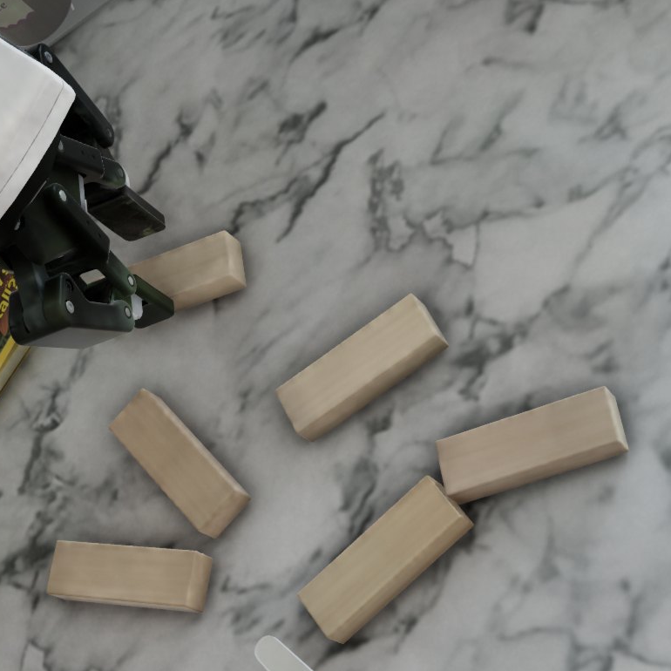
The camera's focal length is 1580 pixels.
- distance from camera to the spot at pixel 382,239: 0.72 meters
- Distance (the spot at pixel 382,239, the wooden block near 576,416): 0.14 meters
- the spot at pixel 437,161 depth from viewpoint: 0.72 meters
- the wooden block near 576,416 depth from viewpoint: 0.63 meters
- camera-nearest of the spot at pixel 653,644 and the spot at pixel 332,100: the spot at pixel 653,644
